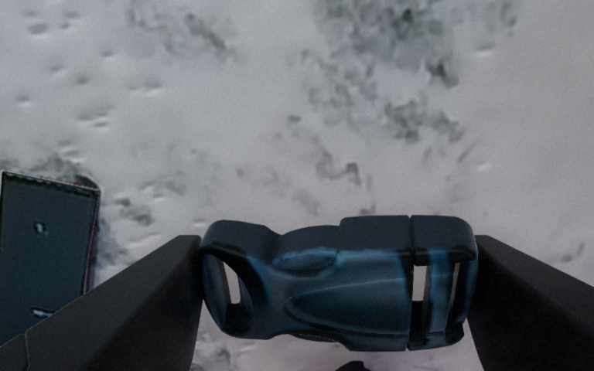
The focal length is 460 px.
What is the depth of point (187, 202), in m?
0.103
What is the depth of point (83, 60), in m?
0.093
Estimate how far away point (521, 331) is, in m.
0.063
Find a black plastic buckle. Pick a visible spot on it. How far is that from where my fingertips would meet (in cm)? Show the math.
Where the fingertips would meet: at (321, 261), depth ≈ 8.5 cm
Black plastic buckle: at (363, 299), depth ≈ 7.2 cm
Ahead = object depth - fingertip depth = 7.2 - 8.5 = -1.3 cm
Right of the fingertips ≈ 0.6 cm
Down from the fingertips ≈ 0.4 cm
Straight-line distance = √(ahead² + right² + down²) = √((-1.3)² + 0.6² + 0.4²) = 1.5 cm
